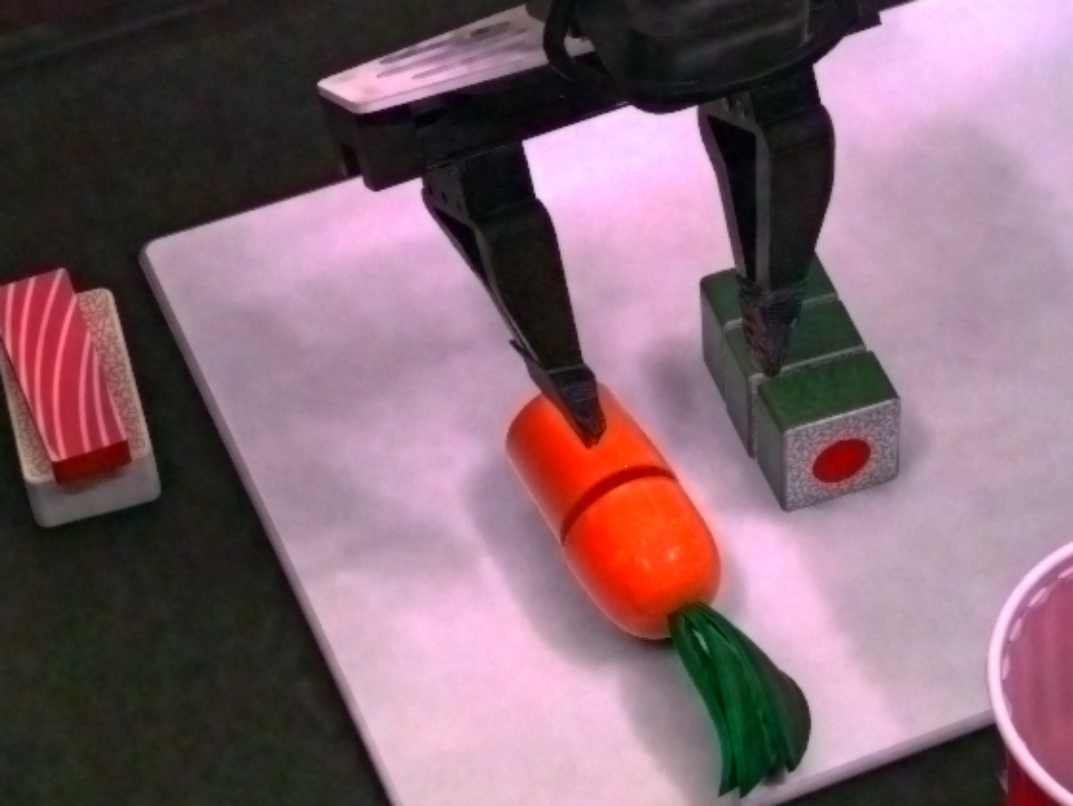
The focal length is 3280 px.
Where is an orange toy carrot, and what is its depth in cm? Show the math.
Location: (649, 596)
Edges: (604, 494), (776, 759)
Size in the image = √((776 - 604)² + (759 - 494)²) = 316 px
Physical size ≈ 8.9 cm
Depth = focal length · physical size / size in the image = 3280 · 8.9 / 316 = 92.4 cm
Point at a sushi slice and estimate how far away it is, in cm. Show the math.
Location: (800, 418)
Edges: (757, 452), (900, 409)
Size in the image = √((900 - 757)² + (452 - 409)²) = 149 px
Physical size ≈ 4.6 cm
Depth = focal length · physical size / size in the image = 3280 · 4.6 / 149 = 101.3 cm
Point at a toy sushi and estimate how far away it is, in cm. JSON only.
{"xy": [50, 335], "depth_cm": 99.2}
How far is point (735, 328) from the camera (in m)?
0.966
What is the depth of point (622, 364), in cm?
101.1
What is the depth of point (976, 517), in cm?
96.4
